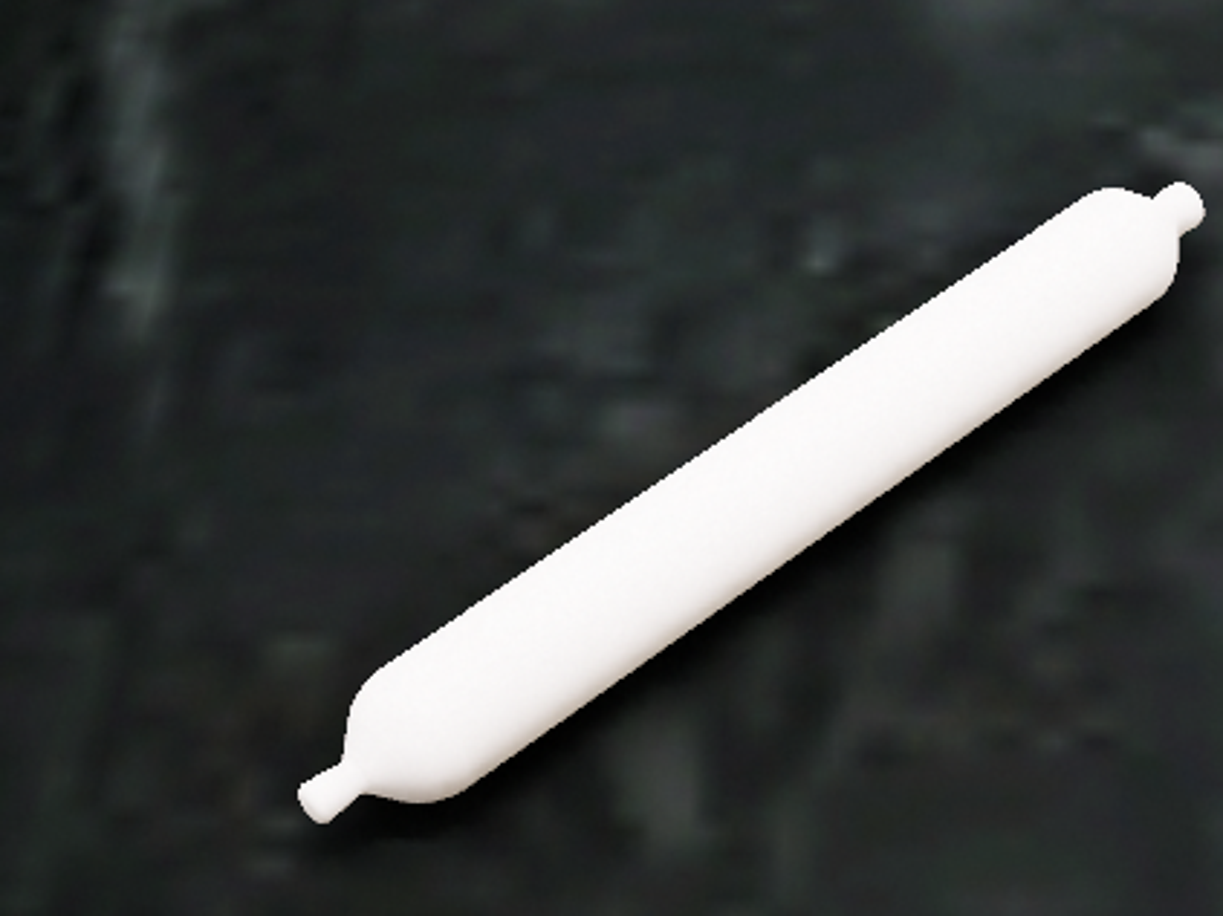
the white cylinder @ (784, 495) width, estimated	1.1 cm
the white cylinder @ (784, 495) depth (from camera)	22.9 cm
